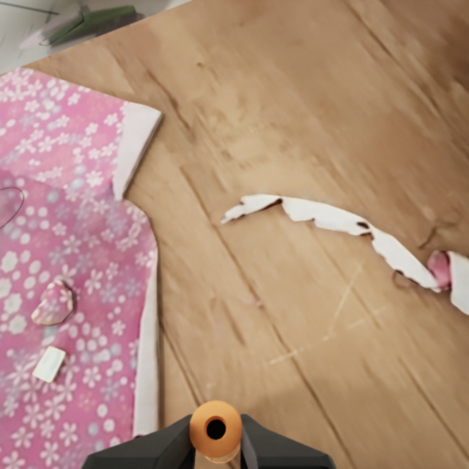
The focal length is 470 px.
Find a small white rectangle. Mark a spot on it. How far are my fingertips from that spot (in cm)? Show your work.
Where the fingertips would meet: pixel (218, 429), depth ≈ 19.0 cm
Small white rectangle: pixel (47, 369), depth ≈ 23.4 cm
Forward = object depth - fingertip depth = 23.4 - 19.0 = 4.4 cm
Right of the fingertips ≈ -8.6 cm
Down from the fingertips ≈ -1.2 cm
Total distance = √(forward² + right² + down²) = √(4.4² + (-8.6)² + (-1.2)²) = 9.7 cm
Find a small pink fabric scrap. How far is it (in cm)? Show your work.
Location: (51, 305)
Opposite edges: (44, 326), (66, 288)
Size in the image = √((66 - 44)² + (326 - 288)²) = 44 px
True size ≈ 2.2 cm
Distance from the camera = focal length × true size / size in the image = 470 × 2.2 / 44 = 23.5 cm
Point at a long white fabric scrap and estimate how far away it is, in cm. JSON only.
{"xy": [439, 278], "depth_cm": 25.6}
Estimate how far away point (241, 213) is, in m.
0.276
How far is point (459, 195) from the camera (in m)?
0.285
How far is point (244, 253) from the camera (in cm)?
26.8
